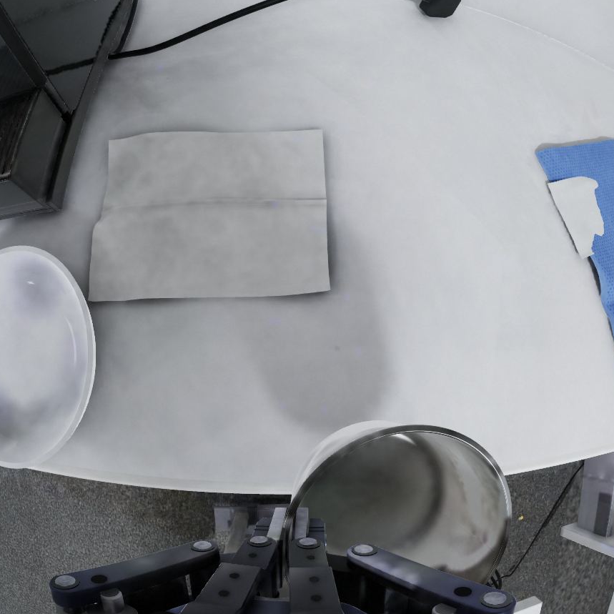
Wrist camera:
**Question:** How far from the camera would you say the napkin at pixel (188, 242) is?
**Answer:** About 272 mm.

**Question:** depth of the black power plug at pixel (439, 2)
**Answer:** About 332 mm.

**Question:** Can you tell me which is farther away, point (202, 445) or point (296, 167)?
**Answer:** Point (296, 167).

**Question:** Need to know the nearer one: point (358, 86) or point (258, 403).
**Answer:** Point (258, 403).

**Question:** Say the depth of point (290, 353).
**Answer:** About 270 mm.

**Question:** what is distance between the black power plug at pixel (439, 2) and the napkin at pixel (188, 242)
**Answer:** About 412 mm.

